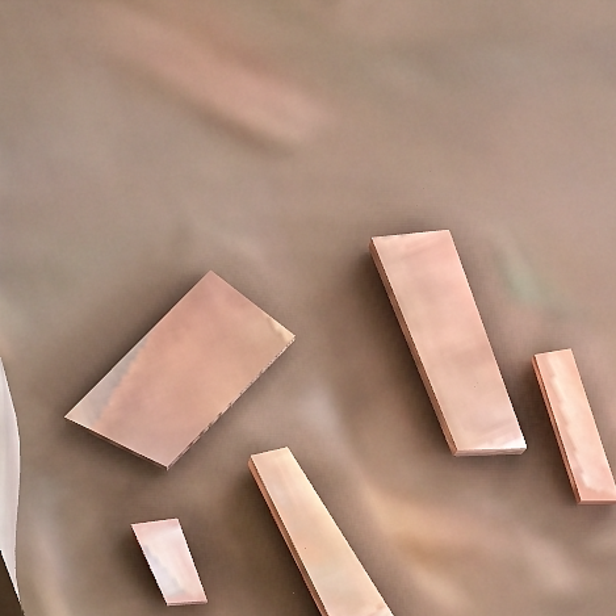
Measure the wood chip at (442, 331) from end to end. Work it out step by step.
Real size: about 4.3 cm
Edge pixels: (407, 233), (486, 455)
Size in the image = sqrt((486 - 407)^2 + (455 - 233)^2) = 236 px
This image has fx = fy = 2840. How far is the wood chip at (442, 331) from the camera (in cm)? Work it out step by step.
Depth = focal length * real size / size in the image = 2840 * 4.3 / 236 = 51.7 cm
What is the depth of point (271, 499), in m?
0.495
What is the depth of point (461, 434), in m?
0.504
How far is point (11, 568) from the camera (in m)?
0.480
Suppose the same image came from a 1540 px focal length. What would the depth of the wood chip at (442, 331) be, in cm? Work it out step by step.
Depth = focal length * real size / size in the image = 1540 * 4.3 / 236 = 28.1 cm
